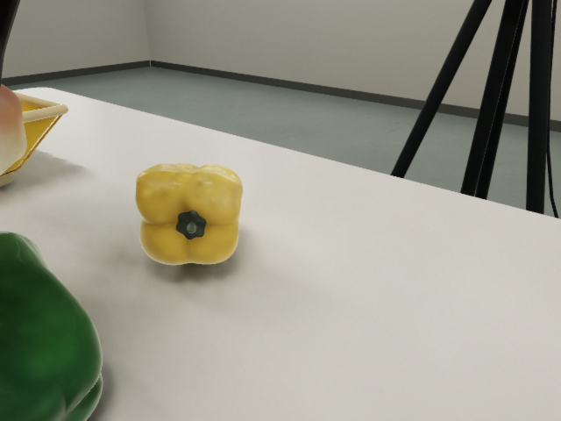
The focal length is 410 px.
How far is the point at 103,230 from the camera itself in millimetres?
324

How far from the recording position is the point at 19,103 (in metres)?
0.153

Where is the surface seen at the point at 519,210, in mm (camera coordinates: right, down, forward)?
(210, 0, 363)

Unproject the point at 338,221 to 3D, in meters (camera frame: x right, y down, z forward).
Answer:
(0.048, 0.009, 0.342)

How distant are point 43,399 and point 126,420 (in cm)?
4.7

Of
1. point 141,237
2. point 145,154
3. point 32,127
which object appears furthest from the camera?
point 145,154

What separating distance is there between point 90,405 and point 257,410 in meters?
0.070

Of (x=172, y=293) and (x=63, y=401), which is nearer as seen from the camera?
(x=63, y=401)

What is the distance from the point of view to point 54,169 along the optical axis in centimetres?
43.4

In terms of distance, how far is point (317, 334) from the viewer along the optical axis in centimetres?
22.7

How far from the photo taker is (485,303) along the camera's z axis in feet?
0.825

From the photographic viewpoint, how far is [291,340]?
22.3 centimetres

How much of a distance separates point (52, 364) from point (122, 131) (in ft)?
1.508

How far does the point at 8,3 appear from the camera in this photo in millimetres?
124

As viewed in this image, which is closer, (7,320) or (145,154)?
(7,320)

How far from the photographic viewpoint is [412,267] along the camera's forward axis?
0.285 metres

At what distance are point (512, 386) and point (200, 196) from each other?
0.615 ft

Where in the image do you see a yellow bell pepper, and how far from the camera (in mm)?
(198,228), 243 mm
